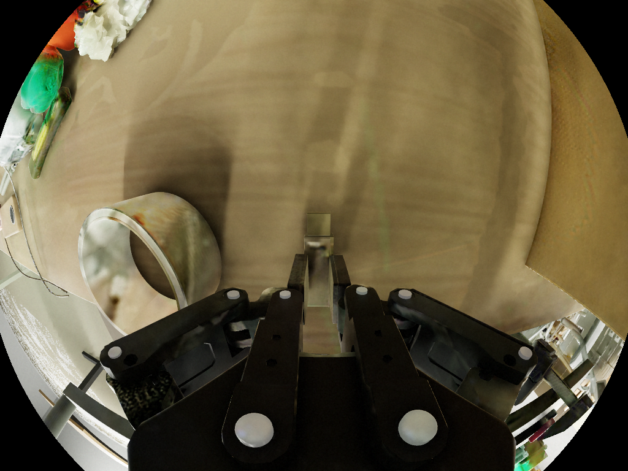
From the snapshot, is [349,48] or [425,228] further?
[425,228]

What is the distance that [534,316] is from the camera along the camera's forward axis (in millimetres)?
167

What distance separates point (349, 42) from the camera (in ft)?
0.321

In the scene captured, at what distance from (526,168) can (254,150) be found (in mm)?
203

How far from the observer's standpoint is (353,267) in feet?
0.461

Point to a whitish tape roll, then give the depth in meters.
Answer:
[186, 274], 0.094 meters

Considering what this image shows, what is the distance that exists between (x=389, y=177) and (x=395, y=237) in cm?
3.7

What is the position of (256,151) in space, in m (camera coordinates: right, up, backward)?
(-0.032, 0.047, -0.119)

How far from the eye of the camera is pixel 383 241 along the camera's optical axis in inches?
5.34

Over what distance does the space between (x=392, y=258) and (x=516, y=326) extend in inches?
7.94

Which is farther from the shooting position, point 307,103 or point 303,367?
point 307,103

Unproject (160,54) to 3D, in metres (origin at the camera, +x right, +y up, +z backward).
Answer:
(-0.105, 0.124, -0.093)

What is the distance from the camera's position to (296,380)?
0.135 feet

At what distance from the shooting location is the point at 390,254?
5.44 inches

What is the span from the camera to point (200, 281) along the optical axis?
108 millimetres

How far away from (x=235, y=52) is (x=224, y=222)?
107 mm

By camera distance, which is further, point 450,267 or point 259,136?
point 450,267

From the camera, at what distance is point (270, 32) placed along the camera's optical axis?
9.5 cm
